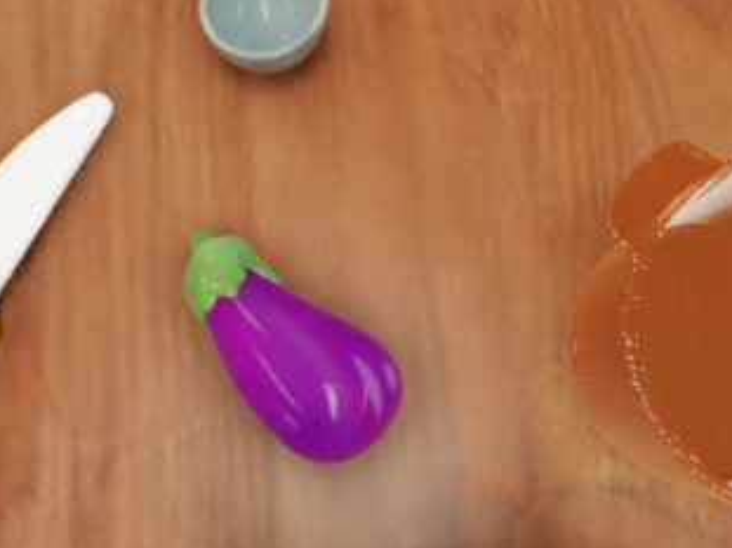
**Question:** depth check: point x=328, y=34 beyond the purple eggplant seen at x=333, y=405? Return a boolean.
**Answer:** true

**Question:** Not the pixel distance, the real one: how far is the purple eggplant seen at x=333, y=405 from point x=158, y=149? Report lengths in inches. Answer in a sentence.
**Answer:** The real-world distance between the purple eggplant seen at x=333, y=405 and point x=158, y=149 is approximately 3.9 in.

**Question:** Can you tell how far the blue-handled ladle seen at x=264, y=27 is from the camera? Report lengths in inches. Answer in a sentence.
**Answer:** In this image, the depth of the blue-handled ladle seen at x=264, y=27 is roughly 7.0 in.

